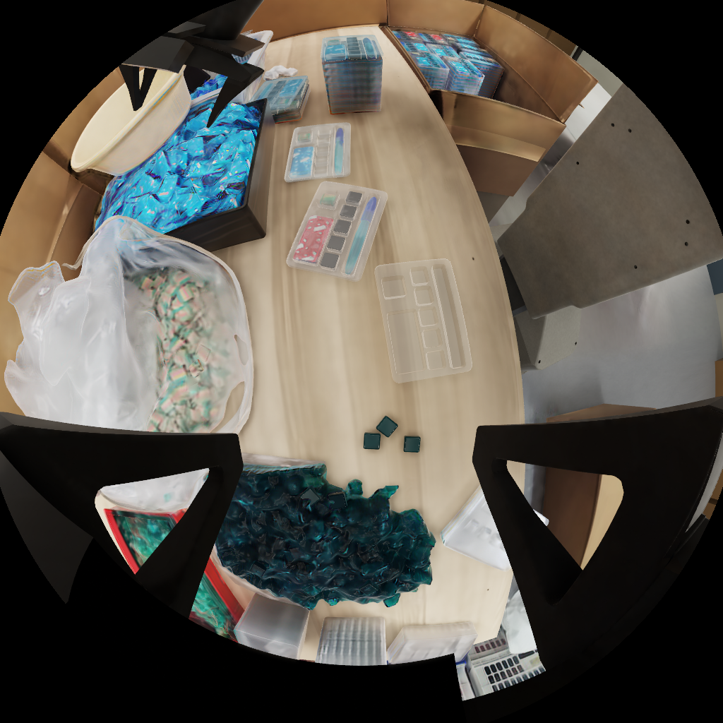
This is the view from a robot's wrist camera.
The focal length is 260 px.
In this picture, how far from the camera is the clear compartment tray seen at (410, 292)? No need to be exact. 32 cm
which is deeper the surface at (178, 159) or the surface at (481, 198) the surface at (481, 198)
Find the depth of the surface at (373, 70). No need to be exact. 25 cm
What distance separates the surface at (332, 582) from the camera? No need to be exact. 28 cm
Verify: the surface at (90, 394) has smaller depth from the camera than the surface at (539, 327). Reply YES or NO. YES
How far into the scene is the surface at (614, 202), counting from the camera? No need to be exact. 15 cm
